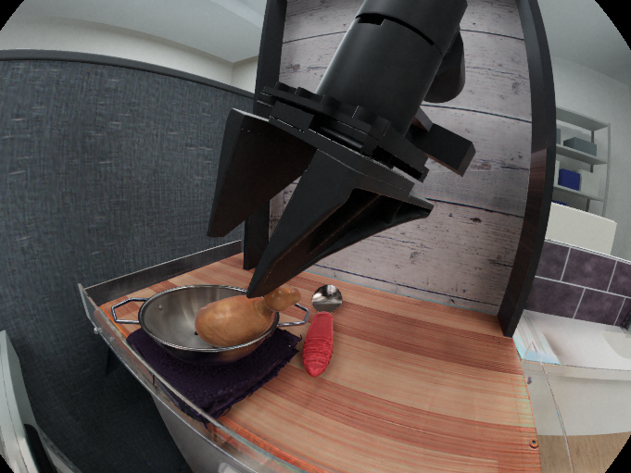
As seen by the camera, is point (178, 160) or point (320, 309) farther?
point (178, 160)

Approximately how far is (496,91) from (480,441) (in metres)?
0.317

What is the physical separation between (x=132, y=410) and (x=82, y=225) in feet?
1.041

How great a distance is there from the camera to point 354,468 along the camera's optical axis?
0.310ft

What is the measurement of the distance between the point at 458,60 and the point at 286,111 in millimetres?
137

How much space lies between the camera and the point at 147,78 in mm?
253

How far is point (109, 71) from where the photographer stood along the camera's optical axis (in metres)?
0.201

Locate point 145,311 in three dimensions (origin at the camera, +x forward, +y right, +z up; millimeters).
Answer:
(147, -118, -52)

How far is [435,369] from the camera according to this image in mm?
172

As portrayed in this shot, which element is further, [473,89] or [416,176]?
[473,89]

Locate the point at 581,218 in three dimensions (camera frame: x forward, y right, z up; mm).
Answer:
(524, 873, 65)

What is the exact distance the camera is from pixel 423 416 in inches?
5.02

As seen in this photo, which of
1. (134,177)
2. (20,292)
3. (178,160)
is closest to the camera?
(20,292)

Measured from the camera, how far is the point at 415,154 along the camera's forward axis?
0.128 m

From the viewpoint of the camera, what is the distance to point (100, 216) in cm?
24.3

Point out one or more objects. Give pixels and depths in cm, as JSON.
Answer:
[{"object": "spoon", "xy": [323, 346], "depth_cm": 18.3}, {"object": "silver metal kadai", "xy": [171, 321], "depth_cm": 17.5}]

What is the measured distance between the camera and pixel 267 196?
6.58 inches

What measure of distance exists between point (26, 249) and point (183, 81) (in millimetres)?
315
